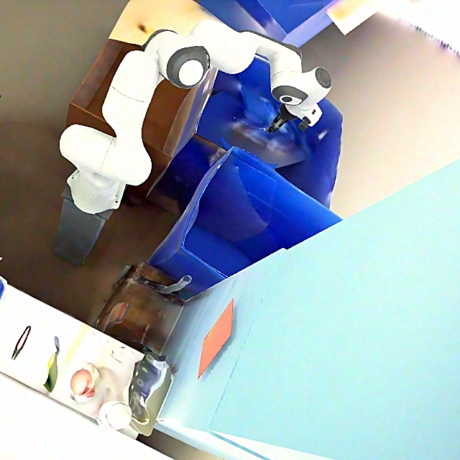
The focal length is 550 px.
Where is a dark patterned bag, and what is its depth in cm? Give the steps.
Position in the image: (153, 374)
Opposite edges: (135, 431), (158, 355)
Apparent size = √((158 - 135)² + (431 - 355)²) = 79 px
Actual size ≈ 22.6 cm
Depth = focal length · actual size / apparent size = 550 · 22.6 / 79 = 157.3 cm
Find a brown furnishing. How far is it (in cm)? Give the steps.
Position in the image: (149, 311)
Opposite edges: (124, 339), (158, 270)
Apparent size = √((158 - 124)² + (339 - 270)²) = 77 px
Actual size ≈ 29.4 cm
Depth = focal length · actual size / apparent size = 550 · 29.4 / 77 = 210.0 cm
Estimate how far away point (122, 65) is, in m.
1.392
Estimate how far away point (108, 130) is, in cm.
234.7
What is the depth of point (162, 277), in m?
2.162
